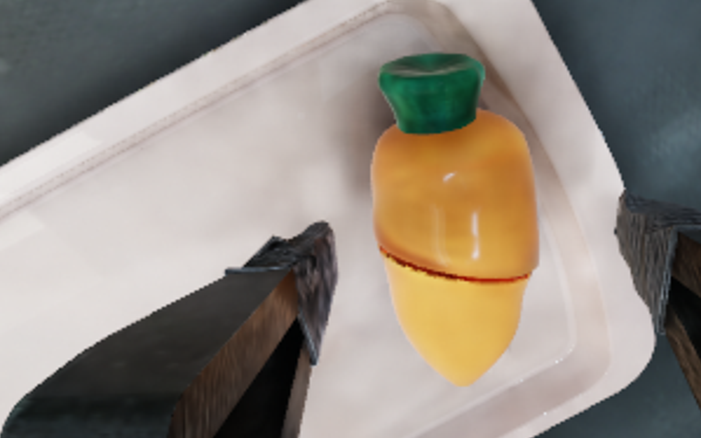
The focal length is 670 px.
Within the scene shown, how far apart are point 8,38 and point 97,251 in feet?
0.161

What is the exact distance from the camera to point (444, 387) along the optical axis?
0.662ft

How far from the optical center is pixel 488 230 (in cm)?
12.6

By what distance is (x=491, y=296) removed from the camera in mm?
138

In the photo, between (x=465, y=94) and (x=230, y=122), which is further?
(x=230, y=122)

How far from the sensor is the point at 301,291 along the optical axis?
0.126 meters

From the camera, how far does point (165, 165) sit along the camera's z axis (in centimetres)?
14.9

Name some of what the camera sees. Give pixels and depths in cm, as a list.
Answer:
- orange toy food [437, 188]: 12.3 cm

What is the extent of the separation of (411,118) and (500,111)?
3.0 centimetres

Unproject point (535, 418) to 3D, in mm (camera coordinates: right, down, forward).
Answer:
(56, 60, 199)

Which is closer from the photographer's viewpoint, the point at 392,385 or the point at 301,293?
the point at 301,293

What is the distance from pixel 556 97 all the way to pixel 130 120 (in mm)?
86

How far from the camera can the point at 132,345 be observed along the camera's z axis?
0.311ft

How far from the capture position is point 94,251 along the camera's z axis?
0.521 feet

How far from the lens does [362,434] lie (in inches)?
8.19

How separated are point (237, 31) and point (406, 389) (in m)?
0.115

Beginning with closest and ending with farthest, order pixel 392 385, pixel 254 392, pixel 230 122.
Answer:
pixel 254 392 → pixel 230 122 → pixel 392 385

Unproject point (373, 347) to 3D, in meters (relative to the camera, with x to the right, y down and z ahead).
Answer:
(0.007, 0.036, 0.188)
